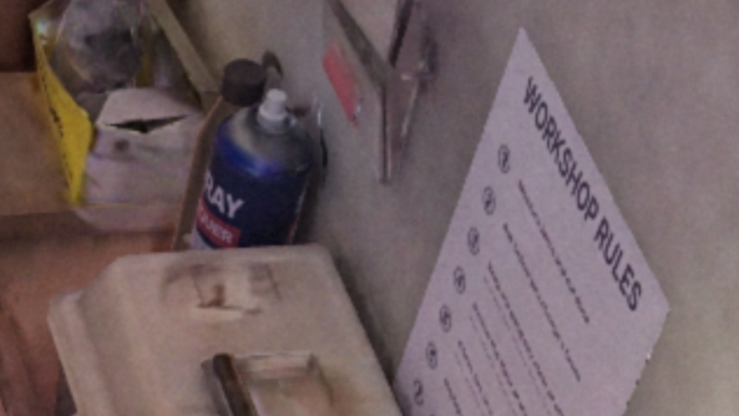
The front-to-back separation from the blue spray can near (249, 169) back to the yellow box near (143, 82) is twenty-seven centimetres.
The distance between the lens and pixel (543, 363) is one hundred forty-nine centimetres.
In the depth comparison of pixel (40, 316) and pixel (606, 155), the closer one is pixel (606, 155).
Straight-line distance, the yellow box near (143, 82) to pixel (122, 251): fifteen centimetres.
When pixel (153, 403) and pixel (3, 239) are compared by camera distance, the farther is pixel (3, 239).
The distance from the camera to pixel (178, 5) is two hundred two centimetres.
